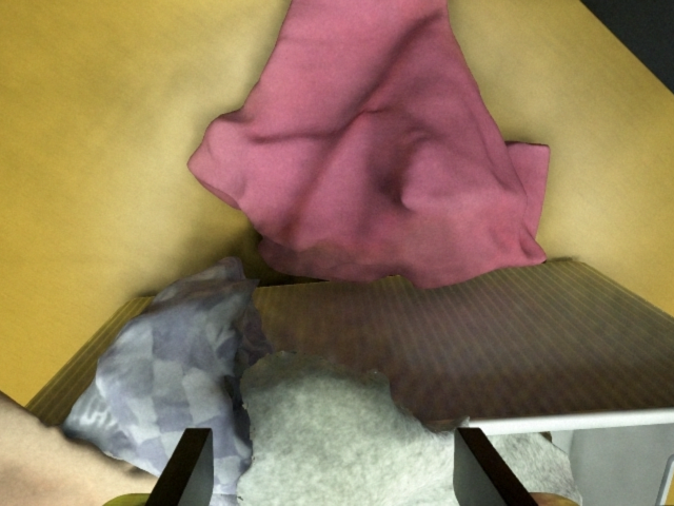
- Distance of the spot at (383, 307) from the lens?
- Close to 27.5cm.
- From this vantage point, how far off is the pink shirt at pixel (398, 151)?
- Somewhere near 21.3cm.
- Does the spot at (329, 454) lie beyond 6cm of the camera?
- Yep
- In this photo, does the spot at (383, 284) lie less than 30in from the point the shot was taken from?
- Yep
